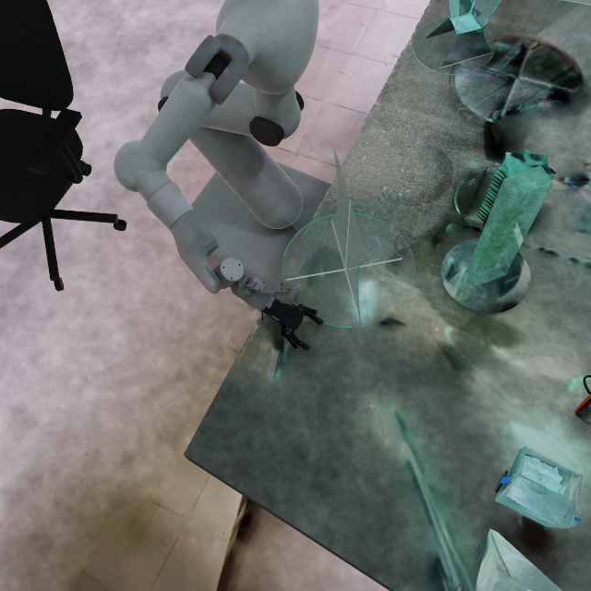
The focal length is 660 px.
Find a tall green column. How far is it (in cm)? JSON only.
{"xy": [498, 267], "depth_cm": 155.1}
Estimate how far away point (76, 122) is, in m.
2.244
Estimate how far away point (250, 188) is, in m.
2.211
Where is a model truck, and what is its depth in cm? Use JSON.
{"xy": [536, 494], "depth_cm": 125.3}
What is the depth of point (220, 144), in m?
2.115
